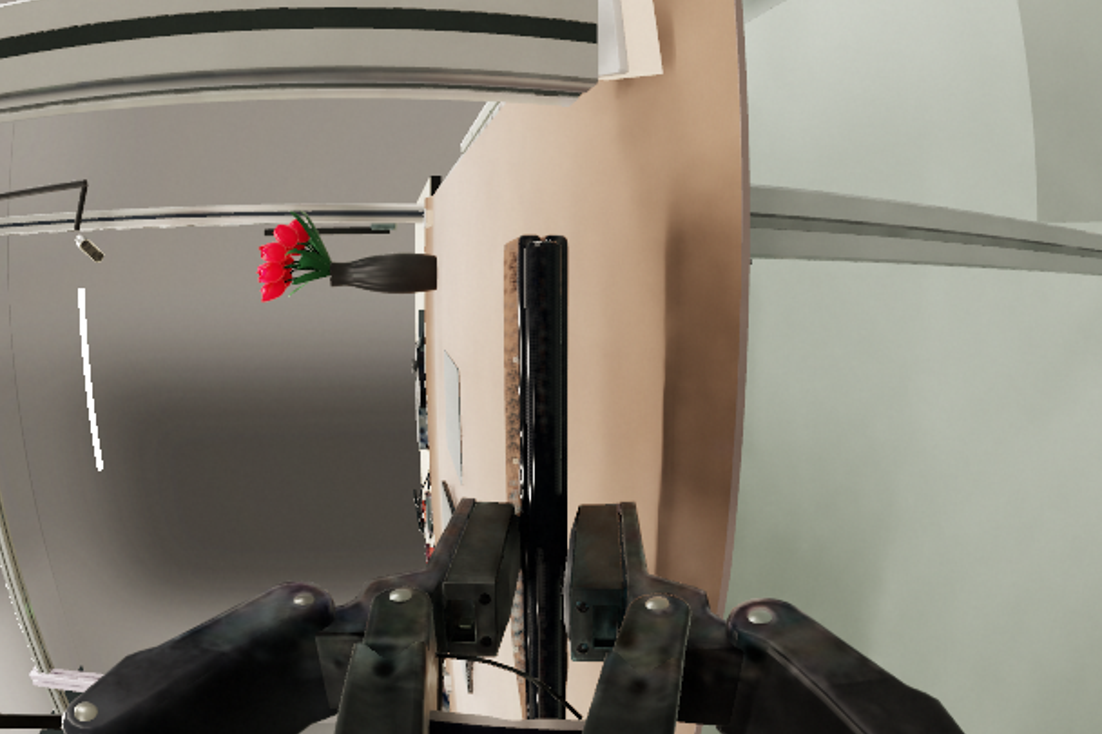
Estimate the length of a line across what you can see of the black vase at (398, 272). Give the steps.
Actual size ≈ 19.7 cm
Edges: (330, 272), (436, 272)
Size in the image = 436 - 330 = 106 px
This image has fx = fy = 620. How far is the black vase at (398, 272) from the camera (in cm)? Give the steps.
Distance = focal length · actual size / size in the image = 620 · 19.7 / 106 = 115.2 cm
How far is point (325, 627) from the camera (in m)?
0.100
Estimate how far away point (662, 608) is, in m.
0.105
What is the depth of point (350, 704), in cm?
7.1
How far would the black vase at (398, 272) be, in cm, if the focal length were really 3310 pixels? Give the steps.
Distance = focal length · actual size / size in the image = 3310 · 19.7 / 106 = 615.2 cm
